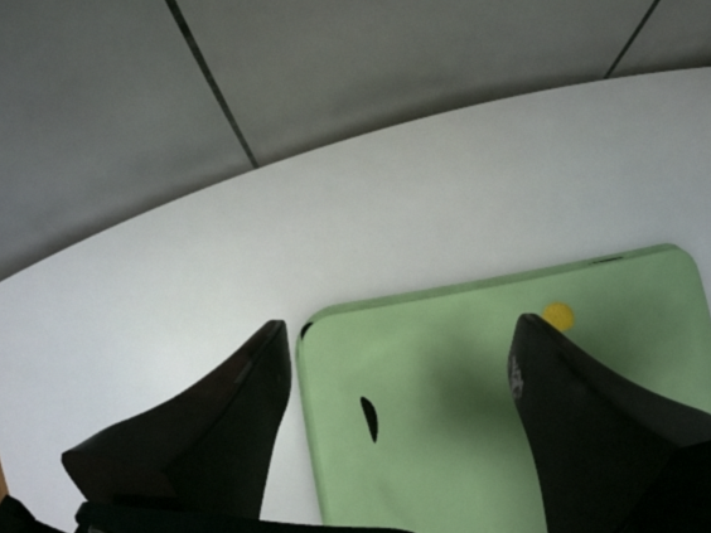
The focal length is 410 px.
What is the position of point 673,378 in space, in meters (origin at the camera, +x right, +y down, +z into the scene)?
(0.264, 0.093, 0.258)

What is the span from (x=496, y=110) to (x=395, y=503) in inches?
13.34

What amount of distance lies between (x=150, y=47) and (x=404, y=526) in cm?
34.7

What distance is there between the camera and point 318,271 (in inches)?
12.34

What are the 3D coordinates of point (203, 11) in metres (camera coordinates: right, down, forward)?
(-0.085, -0.141, 0.185)

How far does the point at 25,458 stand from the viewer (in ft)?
0.916

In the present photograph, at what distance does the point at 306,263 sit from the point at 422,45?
0.193m

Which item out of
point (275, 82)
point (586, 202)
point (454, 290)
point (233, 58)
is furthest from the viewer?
point (586, 202)

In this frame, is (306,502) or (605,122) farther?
(605,122)

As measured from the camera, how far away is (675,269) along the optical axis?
284 millimetres

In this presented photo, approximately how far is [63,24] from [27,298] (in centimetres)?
29.1

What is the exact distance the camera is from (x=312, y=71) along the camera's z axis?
0.269m

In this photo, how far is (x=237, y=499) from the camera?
2.87 inches

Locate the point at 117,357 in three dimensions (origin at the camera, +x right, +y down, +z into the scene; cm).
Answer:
(-20.2, 7.7, 30.2)

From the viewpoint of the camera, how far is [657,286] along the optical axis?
11.04 inches

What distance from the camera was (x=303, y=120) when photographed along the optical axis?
0.322 metres

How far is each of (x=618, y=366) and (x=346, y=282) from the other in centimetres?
22.5

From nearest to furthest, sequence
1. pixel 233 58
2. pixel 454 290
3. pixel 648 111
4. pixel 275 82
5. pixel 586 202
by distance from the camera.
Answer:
1. pixel 233 58
2. pixel 275 82
3. pixel 454 290
4. pixel 586 202
5. pixel 648 111

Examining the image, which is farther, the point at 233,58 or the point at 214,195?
the point at 214,195

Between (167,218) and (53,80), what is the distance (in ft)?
0.544

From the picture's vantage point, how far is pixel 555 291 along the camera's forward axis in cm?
28.5

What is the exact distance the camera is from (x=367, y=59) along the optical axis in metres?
0.276

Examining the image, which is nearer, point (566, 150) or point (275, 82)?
point (275, 82)
